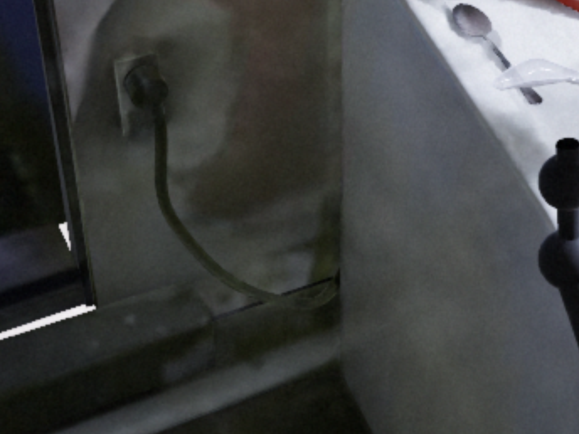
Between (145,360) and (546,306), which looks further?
(145,360)

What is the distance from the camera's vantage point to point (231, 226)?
8.659ft

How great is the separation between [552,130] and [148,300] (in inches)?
40.28

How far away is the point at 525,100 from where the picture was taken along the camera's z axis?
1798 millimetres

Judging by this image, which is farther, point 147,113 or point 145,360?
point 145,360

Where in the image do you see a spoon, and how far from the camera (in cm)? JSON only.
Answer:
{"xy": [465, 12], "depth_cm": 189.0}

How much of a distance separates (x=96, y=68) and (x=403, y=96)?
500 millimetres

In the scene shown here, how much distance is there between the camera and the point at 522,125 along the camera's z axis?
1.77 m

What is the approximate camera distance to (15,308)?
2.62 metres

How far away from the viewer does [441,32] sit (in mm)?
1871

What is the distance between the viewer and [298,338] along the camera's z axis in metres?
2.73

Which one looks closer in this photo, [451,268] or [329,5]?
[451,268]

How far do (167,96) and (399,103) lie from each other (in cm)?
48.1

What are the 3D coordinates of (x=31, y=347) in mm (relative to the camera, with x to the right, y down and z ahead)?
(-385, 195, 2580)

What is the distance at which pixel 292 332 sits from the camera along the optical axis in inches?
107.85

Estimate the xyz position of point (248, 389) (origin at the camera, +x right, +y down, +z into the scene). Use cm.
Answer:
(-6.4, 26.8, 266.3)

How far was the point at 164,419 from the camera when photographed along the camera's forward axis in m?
2.63

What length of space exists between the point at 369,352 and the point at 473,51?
73.3cm
